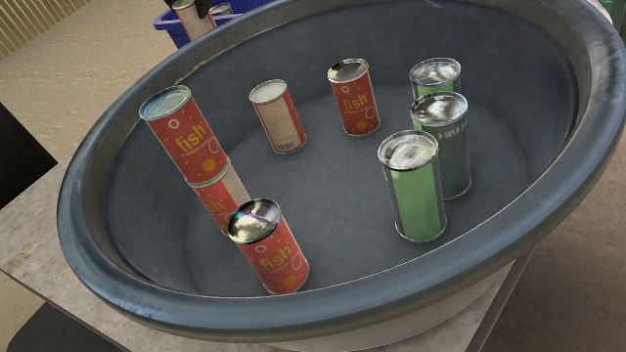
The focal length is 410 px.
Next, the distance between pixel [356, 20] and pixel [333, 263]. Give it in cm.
Approx. 35.3 cm

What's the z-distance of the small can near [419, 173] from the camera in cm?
Approx. 33.8 cm

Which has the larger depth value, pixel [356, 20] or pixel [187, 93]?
Pixel [356, 20]

